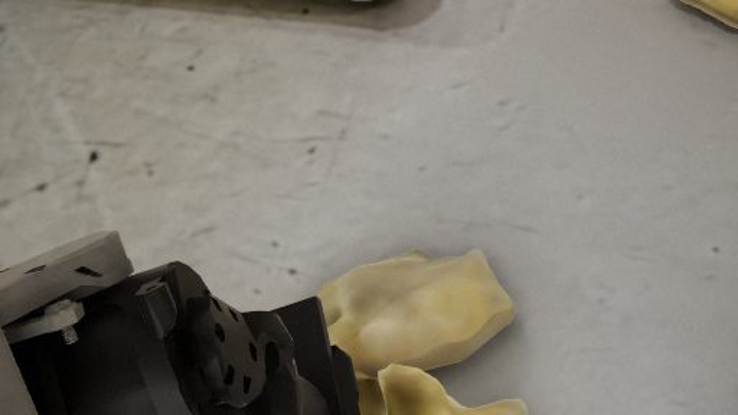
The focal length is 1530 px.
Between pixel (x=167, y=310) and pixel (x=374, y=352), what's closest to the camera? -> pixel (x=167, y=310)
Quick one: depth of pixel (x=108, y=278)? -> 0.47 meters
What distance separates pixel (x=405, y=319) from the camera? -> 0.72 meters
Estimate depth: pixel (x=147, y=363). -> 0.45 meters
How far does pixel (x=108, y=278) sit from pixel (x=405, y=319)? -> 0.27 meters
Distance between pixel (x=374, y=352) and pixel (x=147, y=363) please -> 0.28 meters
